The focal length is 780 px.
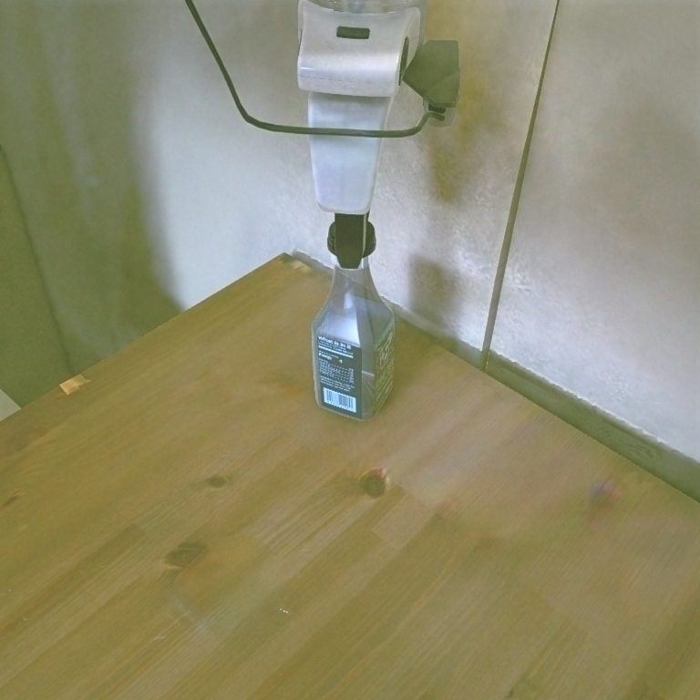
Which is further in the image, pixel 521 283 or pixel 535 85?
pixel 521 283

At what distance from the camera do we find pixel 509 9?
641 mm

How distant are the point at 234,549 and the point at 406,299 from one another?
363mm

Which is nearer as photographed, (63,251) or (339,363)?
(339,363)

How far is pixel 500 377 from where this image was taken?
885 millimetres

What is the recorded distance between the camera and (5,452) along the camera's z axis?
2.410ft

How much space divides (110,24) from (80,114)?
195 millimetres

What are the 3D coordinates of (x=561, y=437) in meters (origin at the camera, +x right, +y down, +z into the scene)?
(0.207, 0.085, 0.767)

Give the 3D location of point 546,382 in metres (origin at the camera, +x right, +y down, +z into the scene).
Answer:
(0.212, 0.035, 0.843)

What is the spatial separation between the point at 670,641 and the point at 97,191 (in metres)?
1.02

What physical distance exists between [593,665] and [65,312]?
51.25 inches

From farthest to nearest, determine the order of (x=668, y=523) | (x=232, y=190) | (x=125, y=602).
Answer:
1. (x=232, y=190)
2. (x=668, y=523)
3. (x=125, y=602)

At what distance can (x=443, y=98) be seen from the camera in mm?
507

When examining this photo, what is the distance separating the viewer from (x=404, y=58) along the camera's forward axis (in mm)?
499

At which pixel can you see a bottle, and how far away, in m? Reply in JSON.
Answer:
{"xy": [340, 367], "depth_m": 0.726}

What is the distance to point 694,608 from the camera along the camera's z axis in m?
0.64

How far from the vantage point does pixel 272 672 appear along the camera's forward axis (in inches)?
23.32

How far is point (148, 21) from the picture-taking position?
3.075ft
